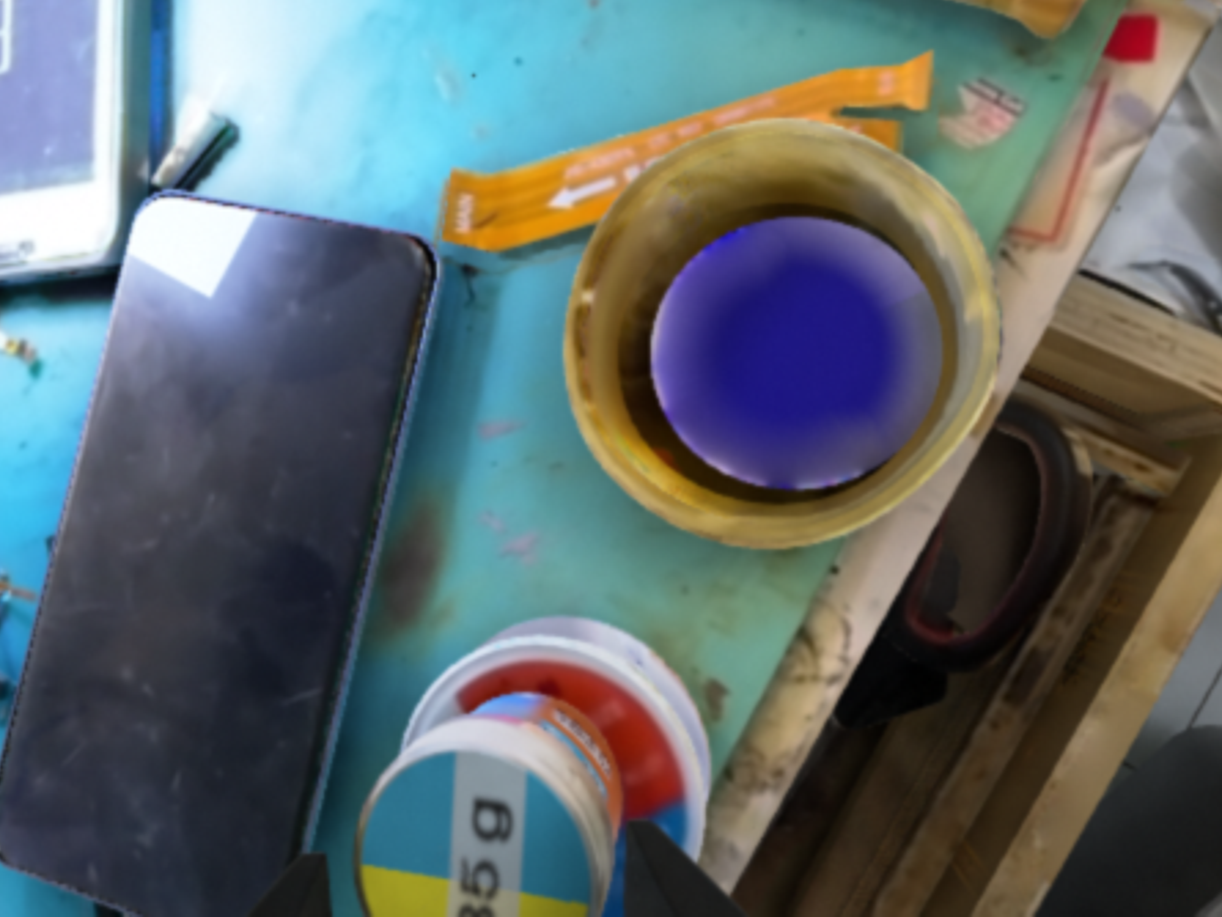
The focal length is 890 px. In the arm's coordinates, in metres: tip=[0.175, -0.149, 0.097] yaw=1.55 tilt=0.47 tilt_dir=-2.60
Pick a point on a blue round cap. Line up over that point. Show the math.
Blue round cap: pixel (847, 361)
Going straight down, the gripper lands at: (517, 816)
Gap right in the image: about 0.053 m
Gap up in the image: about 0.068 m
Image right, in the arm's axes = (cos(yaw), sin(yaw)) = (cos(1.55), sin(1.55)) = (0.021, 1.000)
Image up, in the arm's axes = (-sin(yaw), cos(yaw)) = (-1.000, 0.021)
Move = gap right * image right + gap up * image up = 0.053 * (0.021, 1.000) + 0.068 * (-1.000, 0.021) = (-0.067, 0.054) m
New position = tip + move = (0.175, -0.149) + (-0.067, 0.054) = (0.108, -0.095) m
Length of the move = sqrt((-0.067)^2 + 0.054^2) = 0.086 m
Lined up to begin with (within 0.02 m)? 0.086 >= 0.02, so no
